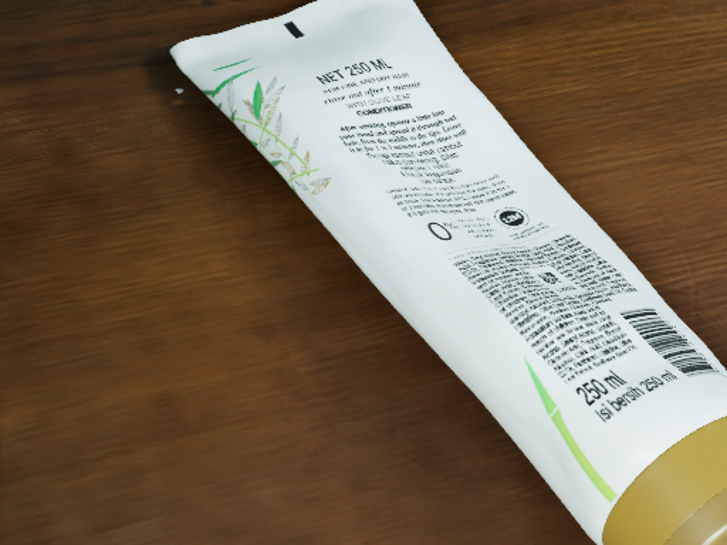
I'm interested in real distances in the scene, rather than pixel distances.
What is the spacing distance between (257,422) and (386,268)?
0.161ft

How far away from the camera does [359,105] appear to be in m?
0.433

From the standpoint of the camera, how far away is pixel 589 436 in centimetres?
35.9

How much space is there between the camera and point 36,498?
1.233 feet

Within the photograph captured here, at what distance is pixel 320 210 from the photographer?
41.9 centimetres

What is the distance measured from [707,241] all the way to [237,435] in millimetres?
150

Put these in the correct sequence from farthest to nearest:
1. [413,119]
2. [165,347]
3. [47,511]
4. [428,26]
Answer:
[428,26]
[413,119]
[165,347]
[47,511]

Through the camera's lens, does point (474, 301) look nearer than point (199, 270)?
Yes

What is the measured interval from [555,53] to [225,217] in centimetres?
12.4

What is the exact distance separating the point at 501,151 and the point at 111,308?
0.367ft

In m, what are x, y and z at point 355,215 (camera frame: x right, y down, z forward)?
(-0.002, -0.014, 0.407)

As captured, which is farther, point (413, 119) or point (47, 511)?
point (413, 119)

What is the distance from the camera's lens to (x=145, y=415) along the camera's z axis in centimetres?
39.4

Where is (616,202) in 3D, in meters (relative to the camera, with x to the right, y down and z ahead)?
(0.072, -0.020, 0.461)

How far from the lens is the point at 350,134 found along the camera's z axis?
16.69 inches

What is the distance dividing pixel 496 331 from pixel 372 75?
9.8 cm

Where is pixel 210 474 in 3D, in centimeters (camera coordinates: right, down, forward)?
(-3.6, 4.8, 38.7)

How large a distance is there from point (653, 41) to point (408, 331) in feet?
0.469

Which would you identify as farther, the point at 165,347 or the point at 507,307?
the point at 165,347

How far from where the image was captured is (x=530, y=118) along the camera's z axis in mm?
476

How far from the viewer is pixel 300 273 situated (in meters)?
0.428

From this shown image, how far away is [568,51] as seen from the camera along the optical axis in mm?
495

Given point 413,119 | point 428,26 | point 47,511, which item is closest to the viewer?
point 47,511
